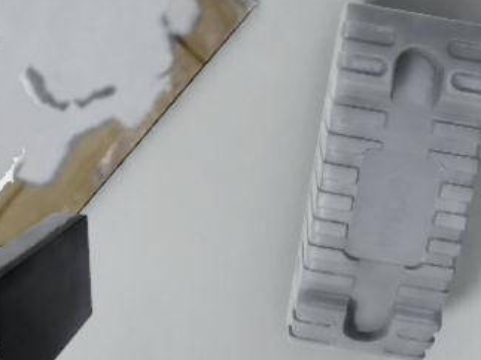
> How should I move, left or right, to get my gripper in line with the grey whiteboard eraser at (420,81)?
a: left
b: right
b: right
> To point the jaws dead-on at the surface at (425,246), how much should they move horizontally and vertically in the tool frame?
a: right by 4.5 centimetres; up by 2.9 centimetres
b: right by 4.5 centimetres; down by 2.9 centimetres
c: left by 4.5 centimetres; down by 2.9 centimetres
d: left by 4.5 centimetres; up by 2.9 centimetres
b: right by 4.5 centimetres; down by 2.9 centimetres
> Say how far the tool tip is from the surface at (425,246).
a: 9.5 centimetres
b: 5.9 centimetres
a: 9.5 centimetres
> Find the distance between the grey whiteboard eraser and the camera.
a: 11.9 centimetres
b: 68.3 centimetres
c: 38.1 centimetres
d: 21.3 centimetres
d: 21.3 centimetres
